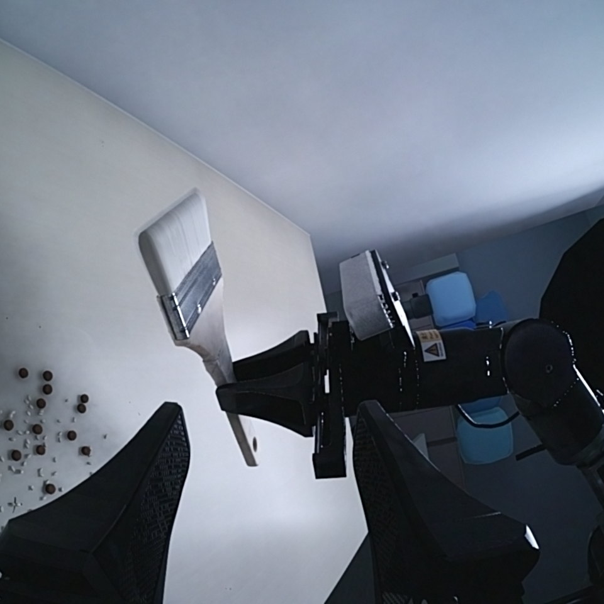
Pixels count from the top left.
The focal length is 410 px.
How far in front of the tool tip does the paint brush at <186, 253> sit along the approach axis, ignoring sideways offset?
about 14.0 centimetres
tool tip to pixel <173, 48>, distance please
about 38.0 centimetres
How far off is pixel <51, 441> from the hand's fingertips?
about 20.6 centimetres
